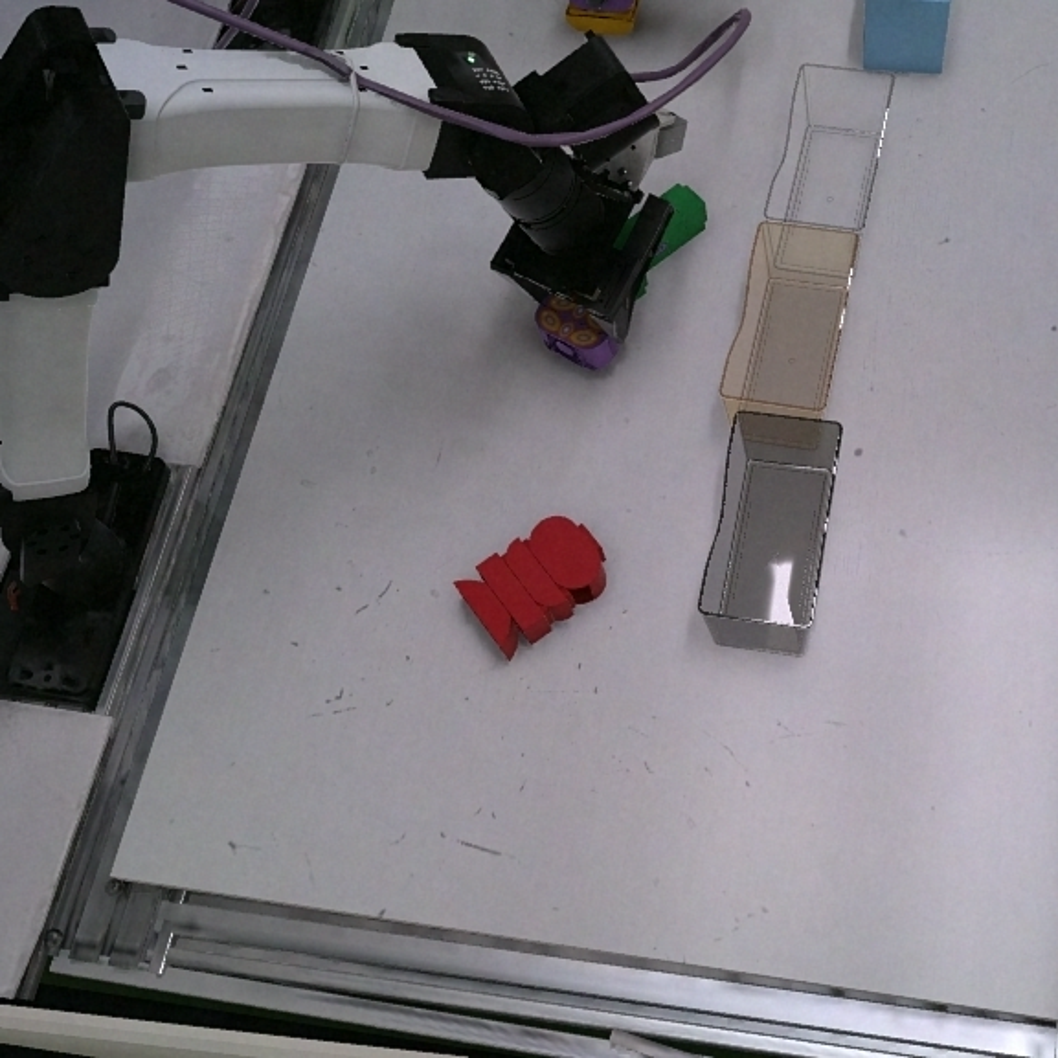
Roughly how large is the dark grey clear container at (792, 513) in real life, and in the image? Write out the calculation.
Physical size ≈ 17.1 cm
Edge pixels: (750, 649), (786, 415)
Size in pixels = √((786 - 750)² + (649 - 415)²) = 237 px
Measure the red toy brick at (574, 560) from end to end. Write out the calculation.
Physical size ≈ 6.9 cm
Edge pixels: (543, 519), (600, 593)
Size in pixels = √((600 - 543)² + (593 - 519)²) = 93 px
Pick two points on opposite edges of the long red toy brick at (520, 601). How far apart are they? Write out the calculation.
Physical size ≈ 7.0 cm
Edge pixels: (488, 558), (546, 635)
Size in pixels = √((546 - 488)² + (635 - 558)²) = 96 px
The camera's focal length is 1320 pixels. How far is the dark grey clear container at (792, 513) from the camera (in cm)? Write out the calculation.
Distance from the camera = focal length · physical size / size in pixels = 1320 · 17.1 / 237 = 95.2 cm
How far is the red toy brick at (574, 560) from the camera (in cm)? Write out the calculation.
Distance from the camera = focal length · physical size / size in pixels = 1320 · 6.9 / 93 = 97.9 cm
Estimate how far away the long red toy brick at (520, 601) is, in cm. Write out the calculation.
Distance from the camera = focal length · physical size / size in pixels = 1320 · 7.0 / 96 = 96.2 cm
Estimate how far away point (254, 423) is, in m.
1.088
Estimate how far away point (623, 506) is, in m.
1.011
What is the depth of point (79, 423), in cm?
84.2
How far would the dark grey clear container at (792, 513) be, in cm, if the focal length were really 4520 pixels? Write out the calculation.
Distance from the camera = focal length · physical size / size in pixels = 4520 · 17.1 / 237 = 326.1 cm
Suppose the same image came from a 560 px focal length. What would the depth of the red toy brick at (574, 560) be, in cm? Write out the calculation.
Distance from the camera = focal length · physical size / size in pixels = 560 · 6.9 / 93 = 41.5 cm
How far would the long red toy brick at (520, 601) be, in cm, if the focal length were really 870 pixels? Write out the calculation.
Distance from the camera = focal length · physical size / size in pixels = 870 · 7.0 / 96 = 63.4 cm
